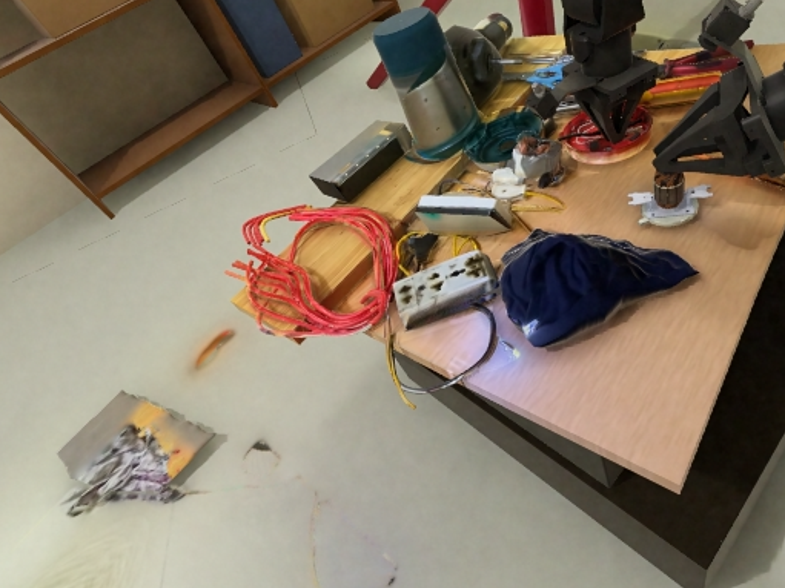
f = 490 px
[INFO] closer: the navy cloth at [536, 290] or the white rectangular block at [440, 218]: navy cloth
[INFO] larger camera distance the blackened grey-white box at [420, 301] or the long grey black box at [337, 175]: long grey black box
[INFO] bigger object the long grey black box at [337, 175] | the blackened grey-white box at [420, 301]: long grey black box
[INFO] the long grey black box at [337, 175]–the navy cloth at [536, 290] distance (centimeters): 38.2
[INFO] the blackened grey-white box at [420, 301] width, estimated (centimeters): 5.7
